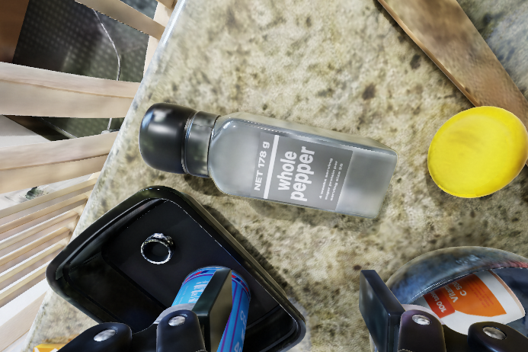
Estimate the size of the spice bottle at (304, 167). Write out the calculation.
Real span ≈ 12.6 cm
Opposite edges: (209, 147), (389, 185)
Span in pixels = √((389 - 209)² + (185 - 147)²) = 184 px
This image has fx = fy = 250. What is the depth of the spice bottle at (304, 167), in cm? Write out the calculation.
Depth = focal length · real span / span in pixels = 250 · 12.6 / 184 = 17.1 cm
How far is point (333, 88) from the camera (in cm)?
20.4
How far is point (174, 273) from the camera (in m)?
0.262
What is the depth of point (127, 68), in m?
1.034
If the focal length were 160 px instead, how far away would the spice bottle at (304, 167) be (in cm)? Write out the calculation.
Depth = focal length · real span / span in pixels = 160 · 12.6 / 184 = 11.0 cm
